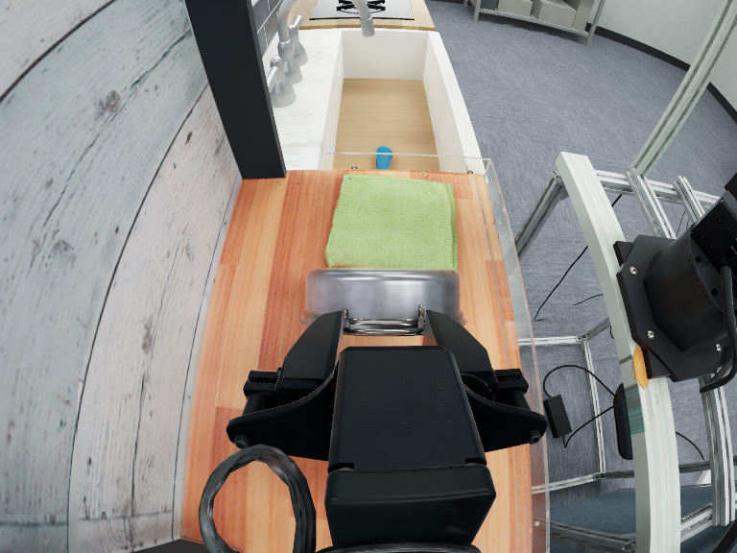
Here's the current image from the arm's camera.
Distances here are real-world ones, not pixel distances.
Question: Point 136,511 and point 81,42: distance?
Answer: 9.7 inches

Question: Tell me the distance from the viewpoint to point 252,190.
Answer: 13.3 inches

Question: Is point 320,125 less than 28 inches from the camera? Write 1 for yes and 0 for no.
Answer: 1

Question: Camera-to-point 555,490 range?
Answer: 29.7 inches

Question: Work out how far point 81,42 is from the camera's viewpoint.
Answer: 3.9 inches

Question: Estimate how far from the lens point 136,511 is.
Answer: 5.7 inches

Question: Depth estimate for point 94,28, please.
Answer: 4.1 inches

